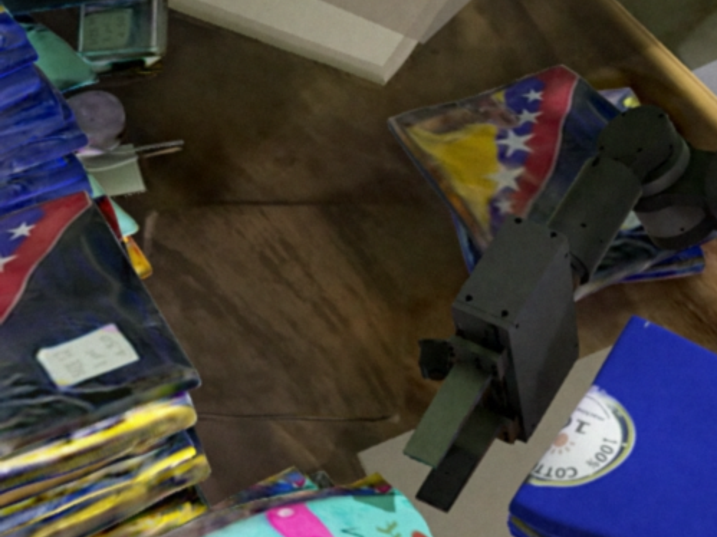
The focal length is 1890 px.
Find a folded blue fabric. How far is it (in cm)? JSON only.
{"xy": [691, 496], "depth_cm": 114.8}
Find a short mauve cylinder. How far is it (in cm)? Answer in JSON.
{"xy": [109, 132], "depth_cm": 158.4}
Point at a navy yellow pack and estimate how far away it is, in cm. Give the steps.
Location: (30, 458)
Opposite edges: (88, 426), (101, 462)
Size in the image = sqrt((101 - 88)**2 + (462 - 426)**2) = 38 px
True size ~ 2.4 cm
Distance from the camera = focal length * true size / size in the image = 1890 * 2.4 / 38 = 119.4 cm
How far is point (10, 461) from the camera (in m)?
1.154
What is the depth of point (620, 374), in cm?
122.4
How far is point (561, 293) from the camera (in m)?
1.289
